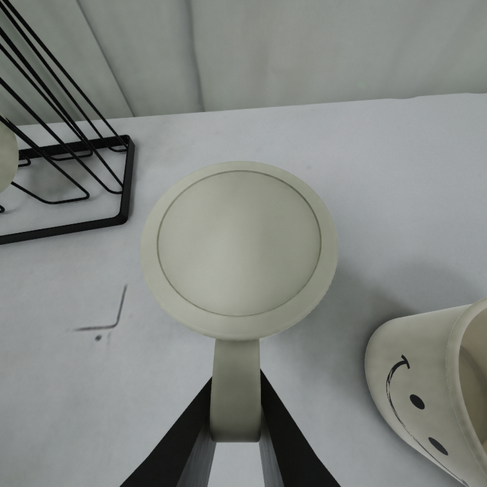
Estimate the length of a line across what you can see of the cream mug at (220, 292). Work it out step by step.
Physical span ≈ 6.1 cm
Edges: (139, 256), (292, 325)
Span in pixels = √((292 - 139)² + (325 - 256)²) = 168 px
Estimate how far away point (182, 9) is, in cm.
21.4
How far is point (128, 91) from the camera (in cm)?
27.6
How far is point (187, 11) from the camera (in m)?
0.22
